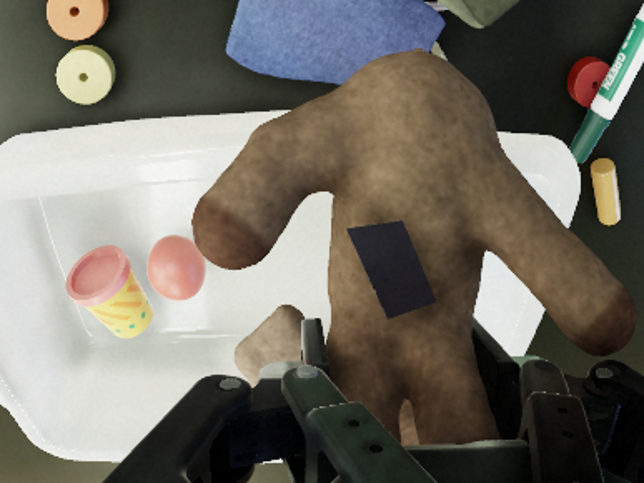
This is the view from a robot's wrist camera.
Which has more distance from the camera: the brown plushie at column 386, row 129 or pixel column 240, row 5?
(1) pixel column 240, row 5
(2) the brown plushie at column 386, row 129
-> 1
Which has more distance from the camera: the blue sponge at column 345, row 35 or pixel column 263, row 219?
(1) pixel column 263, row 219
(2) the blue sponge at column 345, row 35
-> 2
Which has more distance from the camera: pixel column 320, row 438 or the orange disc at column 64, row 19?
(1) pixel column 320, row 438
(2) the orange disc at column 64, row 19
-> 2
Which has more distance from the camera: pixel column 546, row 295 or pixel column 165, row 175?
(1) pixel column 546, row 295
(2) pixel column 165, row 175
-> 2
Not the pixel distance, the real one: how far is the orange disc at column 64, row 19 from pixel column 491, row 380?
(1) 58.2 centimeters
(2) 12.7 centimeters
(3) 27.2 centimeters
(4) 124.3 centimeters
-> 3
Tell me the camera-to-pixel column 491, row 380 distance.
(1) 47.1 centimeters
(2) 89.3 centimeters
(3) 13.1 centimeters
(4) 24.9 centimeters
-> 3
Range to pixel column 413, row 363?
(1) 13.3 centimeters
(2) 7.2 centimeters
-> 1
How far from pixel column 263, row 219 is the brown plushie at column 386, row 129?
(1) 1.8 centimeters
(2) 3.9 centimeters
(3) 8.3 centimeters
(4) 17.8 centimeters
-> 2
